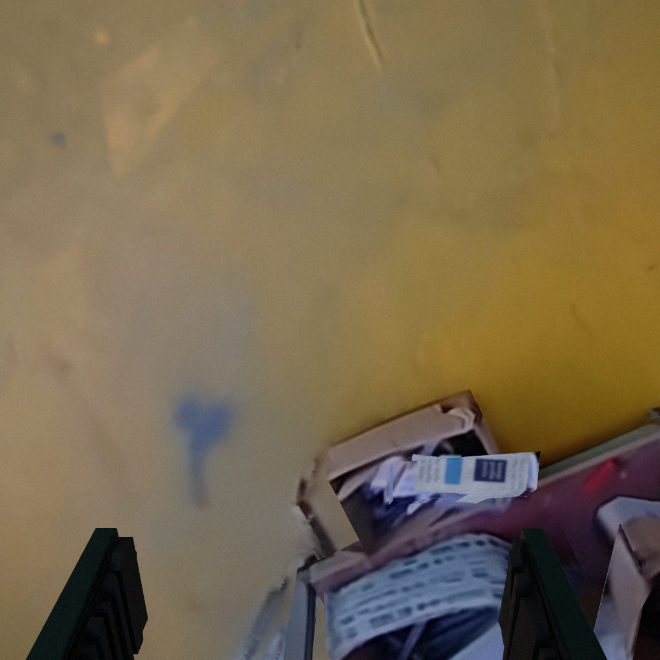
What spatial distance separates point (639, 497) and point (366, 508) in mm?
546

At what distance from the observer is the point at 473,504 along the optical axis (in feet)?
4.233

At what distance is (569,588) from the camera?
10.8 centimetres

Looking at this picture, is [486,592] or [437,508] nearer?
[486,592]

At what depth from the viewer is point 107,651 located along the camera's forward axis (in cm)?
10.6

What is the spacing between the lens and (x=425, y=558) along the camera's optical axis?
1.292 meters

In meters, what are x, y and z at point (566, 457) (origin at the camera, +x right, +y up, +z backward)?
(0.489, -0.265, -1.307)

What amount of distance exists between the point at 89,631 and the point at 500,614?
0.078 m

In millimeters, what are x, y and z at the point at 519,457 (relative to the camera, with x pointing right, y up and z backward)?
(365, -246, -1220)

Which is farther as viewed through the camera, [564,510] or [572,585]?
[564,510]

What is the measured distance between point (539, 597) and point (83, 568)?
7.9 centimetres

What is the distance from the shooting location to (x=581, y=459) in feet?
4.205

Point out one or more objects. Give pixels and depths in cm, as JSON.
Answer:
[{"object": "small cardboard box", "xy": [440, 444], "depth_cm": 124.3}]

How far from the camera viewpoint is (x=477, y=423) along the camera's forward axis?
1.229m

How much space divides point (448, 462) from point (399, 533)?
0.675 ft

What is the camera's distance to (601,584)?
123.4 centimetres

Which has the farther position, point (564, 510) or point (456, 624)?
point (564, 510)

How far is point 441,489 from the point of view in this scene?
4.105 ft
